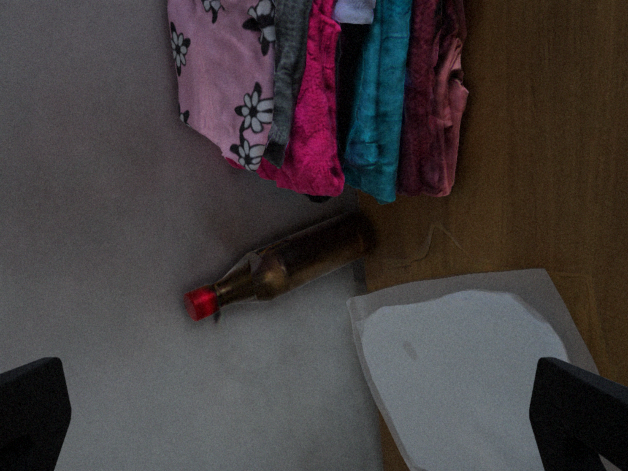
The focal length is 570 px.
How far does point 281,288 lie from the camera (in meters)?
0.60

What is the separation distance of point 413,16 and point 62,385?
408mm

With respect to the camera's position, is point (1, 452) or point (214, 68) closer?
point (1, 452)

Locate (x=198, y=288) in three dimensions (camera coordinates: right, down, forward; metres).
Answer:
(-0.117, 0.054, 0.574)

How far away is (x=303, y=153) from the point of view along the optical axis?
457mm

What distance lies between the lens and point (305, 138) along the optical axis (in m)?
0.45

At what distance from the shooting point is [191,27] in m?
0.47

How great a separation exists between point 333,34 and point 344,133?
88mm

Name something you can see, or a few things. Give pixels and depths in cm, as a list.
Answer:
- brown bottle [327, 249]: 62.8 cm

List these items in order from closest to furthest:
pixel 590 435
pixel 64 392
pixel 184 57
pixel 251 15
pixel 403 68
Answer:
1. pixel 590 435
2. pixel 64 392
3. pixel 251 15
4. pixel 403 68
5. pixel 184 57

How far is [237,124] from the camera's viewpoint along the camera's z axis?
449mm

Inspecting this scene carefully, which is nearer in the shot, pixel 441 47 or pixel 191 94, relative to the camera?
pixel 441 47

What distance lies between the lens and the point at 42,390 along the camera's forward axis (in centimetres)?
9.9

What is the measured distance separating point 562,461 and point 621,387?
19 millimetres

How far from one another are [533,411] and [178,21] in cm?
46.3

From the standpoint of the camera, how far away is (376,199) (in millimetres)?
509

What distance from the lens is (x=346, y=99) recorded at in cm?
46.2

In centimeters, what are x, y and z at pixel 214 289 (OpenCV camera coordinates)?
(-10.0, 5.4, 57.6)
